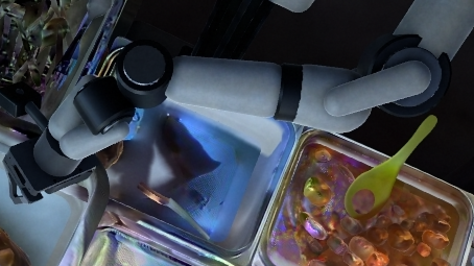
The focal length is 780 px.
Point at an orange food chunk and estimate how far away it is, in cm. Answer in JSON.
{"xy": [313, 185], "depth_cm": 120.6}
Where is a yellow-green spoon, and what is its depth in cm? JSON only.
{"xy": [371, 180], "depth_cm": 123.3}
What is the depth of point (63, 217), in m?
1.180
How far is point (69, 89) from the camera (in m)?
1.237
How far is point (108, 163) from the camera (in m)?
1.171
